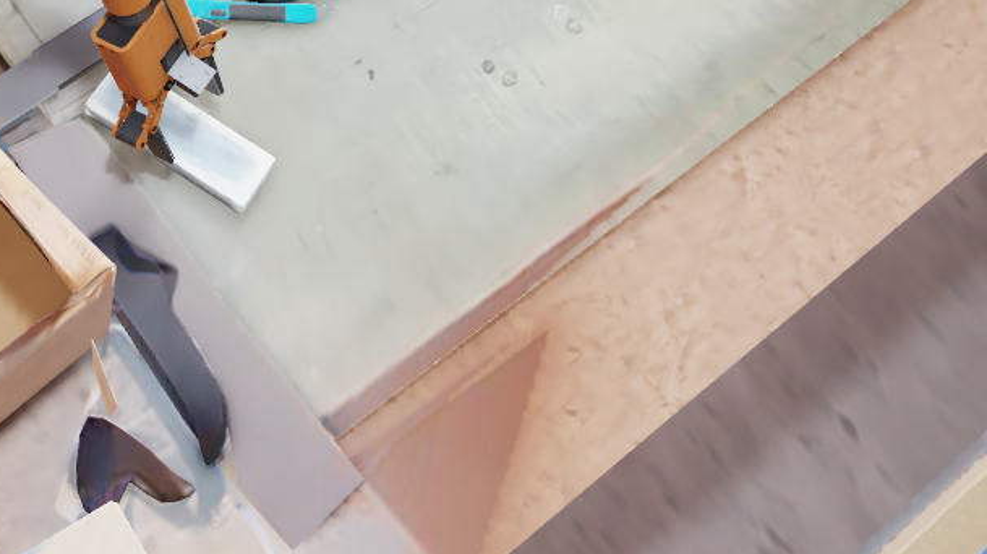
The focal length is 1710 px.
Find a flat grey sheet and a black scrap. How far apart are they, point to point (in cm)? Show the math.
Flat grey sheet: at (269, 467), depth ≈ 156.3 cm
Black scrap: at (132, 287), depth ≈ 159.1 cm
Gap in the image plane ≈ 20.8 cm
Depth gap = 159.1 - 156.3 = 2.8 cm
Distance = √(gap in the image plane² + depth gap²) = √(20.8² + 2.8²) = 21.0 cm
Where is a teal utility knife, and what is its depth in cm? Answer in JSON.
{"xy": [235, 13], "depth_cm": 168.2}
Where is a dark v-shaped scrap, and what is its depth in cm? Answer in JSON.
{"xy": [123, 455], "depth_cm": 155.0}
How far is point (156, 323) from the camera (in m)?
1.586
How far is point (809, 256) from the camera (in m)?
1.737
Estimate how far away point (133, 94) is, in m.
1.482
